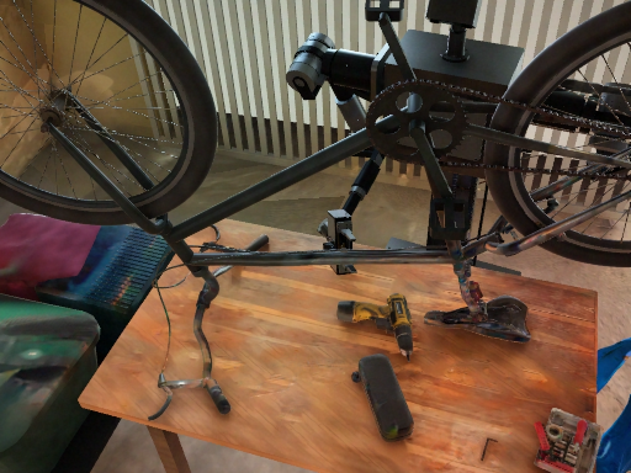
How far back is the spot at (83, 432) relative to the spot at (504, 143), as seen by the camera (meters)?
0.74 meters

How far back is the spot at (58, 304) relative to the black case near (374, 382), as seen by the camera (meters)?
0.44 meters

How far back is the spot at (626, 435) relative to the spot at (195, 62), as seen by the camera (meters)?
0.48 meters

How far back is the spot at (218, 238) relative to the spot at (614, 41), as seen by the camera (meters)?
0.89 meters

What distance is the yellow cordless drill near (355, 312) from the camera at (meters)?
1.79 meters

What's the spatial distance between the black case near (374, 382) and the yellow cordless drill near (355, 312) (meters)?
0.22 meters

